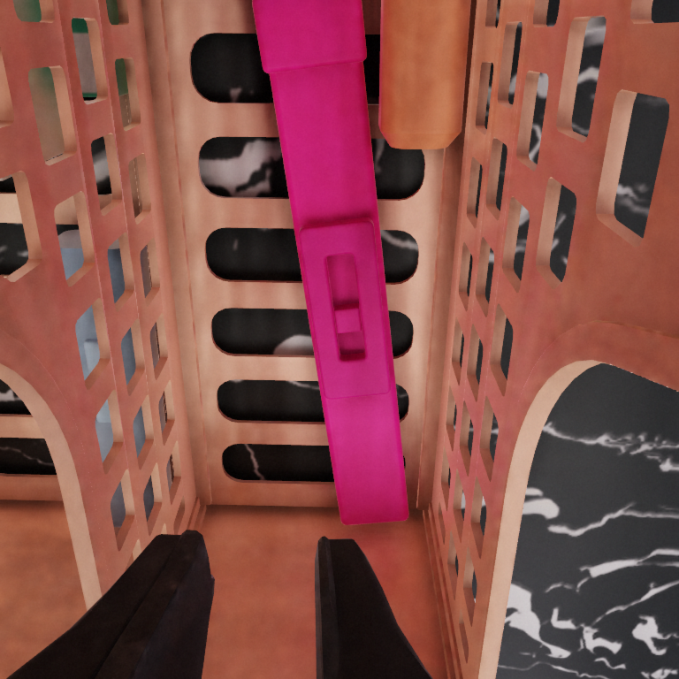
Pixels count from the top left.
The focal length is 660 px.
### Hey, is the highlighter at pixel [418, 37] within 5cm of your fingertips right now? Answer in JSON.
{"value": false}

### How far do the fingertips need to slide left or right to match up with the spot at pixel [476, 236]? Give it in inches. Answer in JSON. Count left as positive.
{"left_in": -1.7}

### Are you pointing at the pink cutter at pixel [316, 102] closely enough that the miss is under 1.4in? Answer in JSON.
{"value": false}

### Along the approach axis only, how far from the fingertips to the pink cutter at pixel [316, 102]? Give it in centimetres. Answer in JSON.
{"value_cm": 6.8}

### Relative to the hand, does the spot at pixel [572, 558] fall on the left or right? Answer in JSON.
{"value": "right"}

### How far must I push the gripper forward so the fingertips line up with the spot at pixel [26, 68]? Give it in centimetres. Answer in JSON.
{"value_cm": 1.0}

